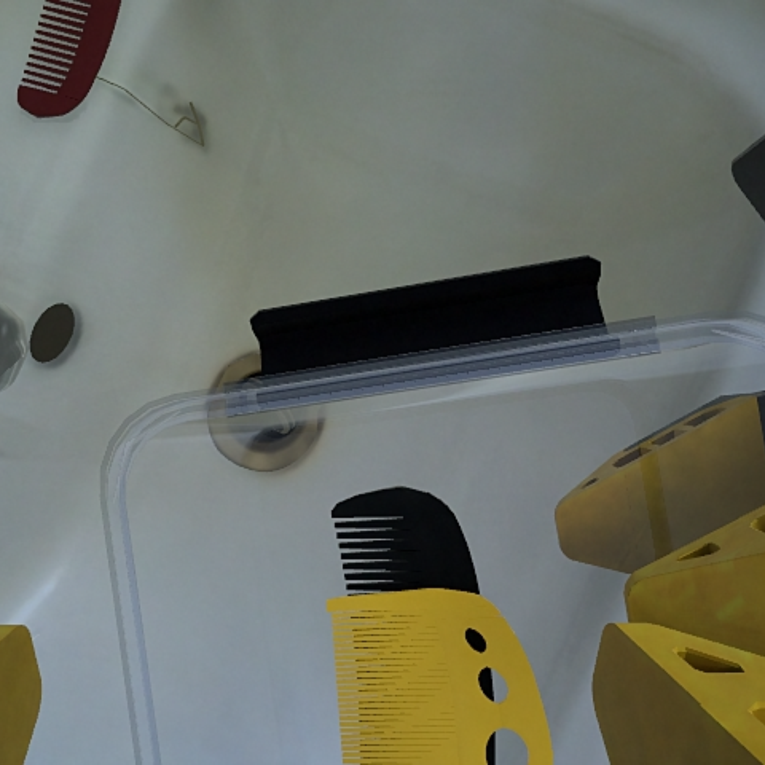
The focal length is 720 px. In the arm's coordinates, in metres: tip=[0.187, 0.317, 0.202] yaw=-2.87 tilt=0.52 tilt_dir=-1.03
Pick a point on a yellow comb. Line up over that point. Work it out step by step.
Yellow comb: pixel (443, 705)
Spot straight below the gripper: (374, 525)
Gap right in the picture ≈ 0.018 m
Gap up in the picture ≈ -0.047 m
Picture right, in the arm's axes = (cos(yaw), sin(yaw)) = (cos(-2.87), sin(-2.87)) = (-0.963, -0.268)
Picture up, in the arm's axes = (-sin(yaw), cos(yaw)) = (0.268, -0.963)
Move = gap right * picture right + gap up * picture up = 0.018 * (-0.963, -0.268) + (-0.047) * (0.268, -0.963) = (-0.030, 0.040) m
Target = tip + move = (0.187, 0.317) + (-0.030, 0.040) = (0.157, 0.357) m
Distance to move = sqrt((-0.030)^2 + 0.040^2) = 0.050 m
Lined up already (within 0.02 m)? 0.050 >= 0.02, so no
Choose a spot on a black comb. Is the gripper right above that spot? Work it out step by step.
Black comb: pixel (419, 533)
Spot straight below the gripper: (374, 525)
Gap right in the picture ≈ 0.012 m
Gap up in the picture ≈ -0.002 m
Picture right, in the arm's axes = (cos(yaw), sin(yaw)) = (cos(-2.87), sin(-2.87)) = (-0.963, -0.268)
Picture up, in the arm's axes = (-sin(yaw), cos(yaw)) = (0.268, -0.963)
Move = gap right * picture right + gap up * picture up = 0.012 * (-0.963, -0.268) + (-0.002) * (0.268, -0.963) = (-0.012, -0.001) m
Target = tip + move = (0.187, 0.317) + (-0.012, -0.001) = (0.175, 0.316) m
Distance to move = sqrt((-0.012)^2 + (-0.001)^2) = 0.012 m
Lined up (within 0.02 m)? 0.012 < 0.02, so yes
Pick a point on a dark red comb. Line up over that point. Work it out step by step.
Dark red comb: pixel (101, 10)
Spot straight below the gripper: (374, 525)
Gap right in the picture ≈ -0.122 m
Gap up in the picture ≈ 0.199 m
Picture right, in the arm's axes = (cos(yaw), sin(yaw)) = (cos(-2.87), sin(-2.87)) = (-0.963, -0.268)
Picture up, in the arm's axes = (-sin(yaw), cos(yaw)) = (0.268, -0.963)
Move = gap right * picture right + gap up * picture up = -0.122 * (-0.963, -0.268) + 0.199 * (0.268, -0.963) = (0.171, -0.159) m
Target = tip + move = (0.187, 0.317) + (0.171, -0.159) = (0.358, 0.158) m
Distance to move = sqrt(0.171^2 + (-0.159)^2) = 0.233 m
Lined up already (within 0.02 m)? 0.233 >= 0.02, so no
